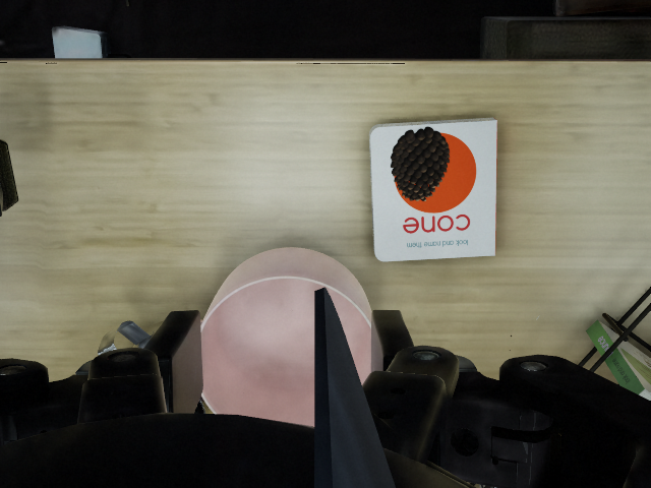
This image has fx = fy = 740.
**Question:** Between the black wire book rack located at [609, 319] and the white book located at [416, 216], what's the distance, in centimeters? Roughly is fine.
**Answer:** Roughly 17 cm

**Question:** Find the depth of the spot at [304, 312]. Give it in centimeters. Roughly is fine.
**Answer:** Roughly 57 cm

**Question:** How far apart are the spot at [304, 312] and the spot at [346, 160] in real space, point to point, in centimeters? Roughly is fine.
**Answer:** Roughly 12 cm

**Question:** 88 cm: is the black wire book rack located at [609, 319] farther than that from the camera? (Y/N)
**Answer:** N

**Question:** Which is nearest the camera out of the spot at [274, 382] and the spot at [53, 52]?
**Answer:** The spot at [274, 382]

